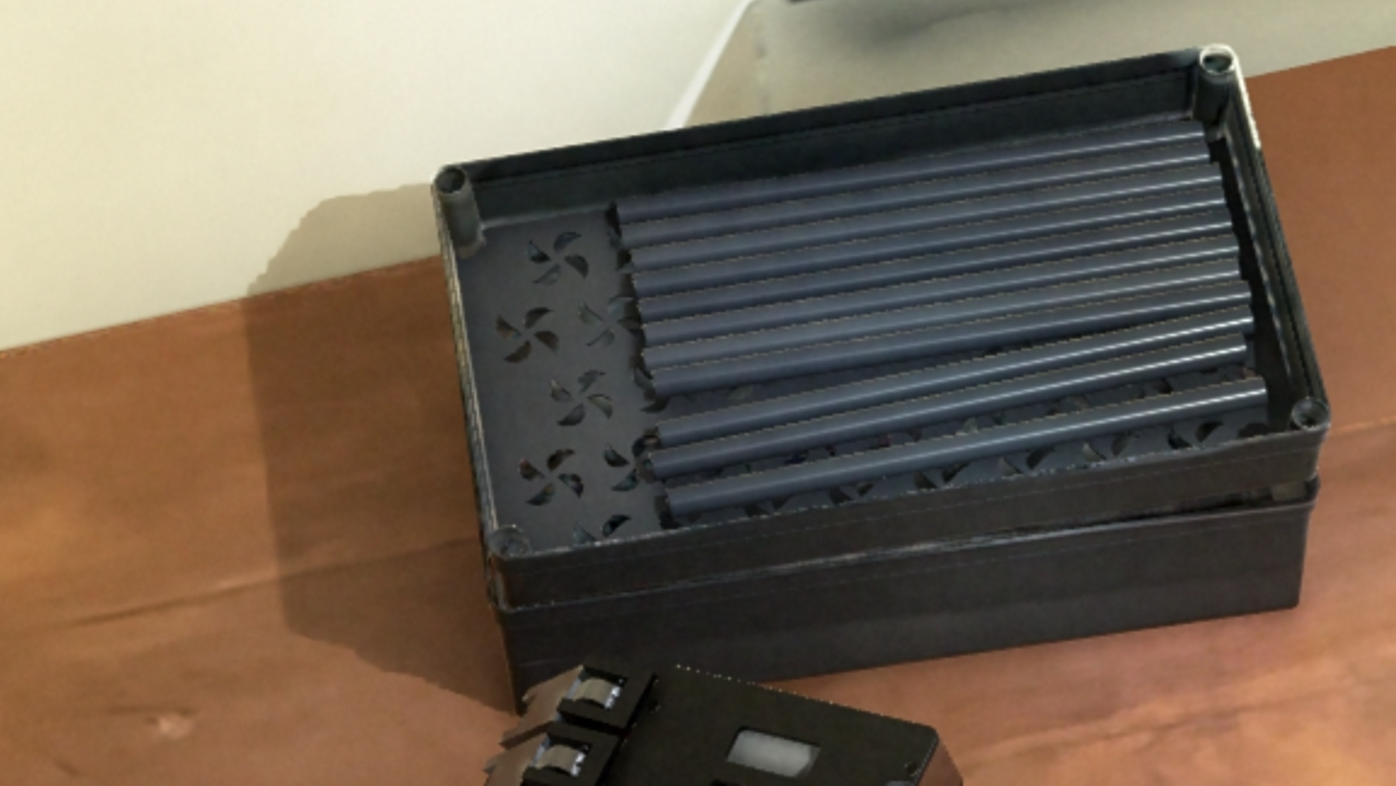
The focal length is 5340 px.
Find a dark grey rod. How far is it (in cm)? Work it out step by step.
Pixel: (1138, 417)
Endpoints: (668, 504), (1267, 390)
Apparent span = √((1267 − 668)² + (504 − 390)²) = 610 px
Real span ≈ 25.6 cm
Depth = focal length × real span ÷ apparent span = 5340 × 25.6 ÷ 610 = 224.1 cm
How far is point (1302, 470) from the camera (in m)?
2.21
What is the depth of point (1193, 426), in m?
2.24
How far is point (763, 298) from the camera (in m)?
2.28
